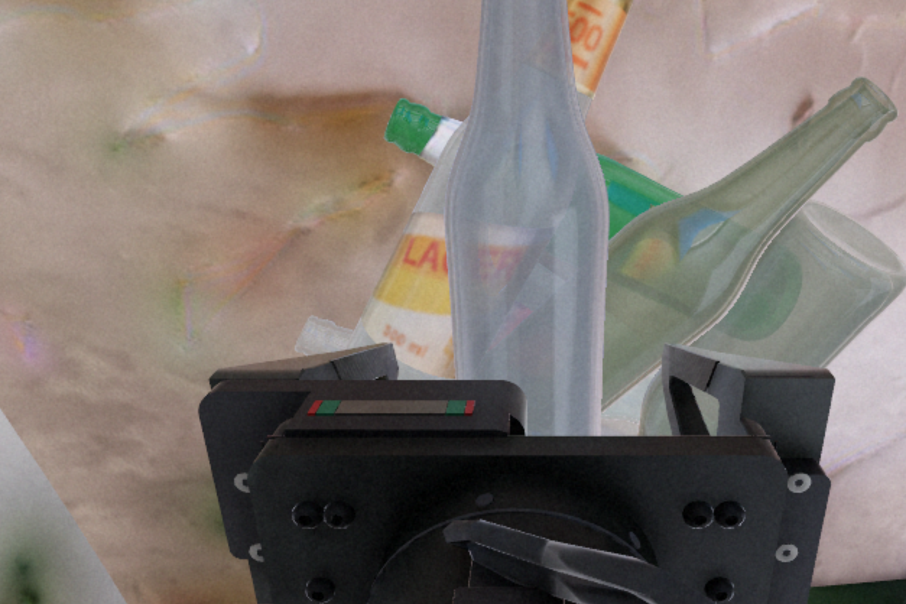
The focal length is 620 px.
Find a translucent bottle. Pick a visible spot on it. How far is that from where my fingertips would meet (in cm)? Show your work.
Where the fingertips would meet: pixel (529, 361), depth: about 22.0 cm
Translucent bottle: pixel (532, 143), depth: about 23.3 cm
Ahead = object depth - fingertip depth = 23.3 - 22.0 = 1.3 cm
Right of the fingertips: about 0.1 cm
Down from the fingertips: about -8.0 cm
Distance = sqrt(ahead^2 + right^2 + down^2) = sqrt(1.3^2 + 0.1^2 + (-8.0)^2) = 8.1 cm
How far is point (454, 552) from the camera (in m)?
0.10
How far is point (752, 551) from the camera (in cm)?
12.4
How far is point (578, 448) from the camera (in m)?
0.12
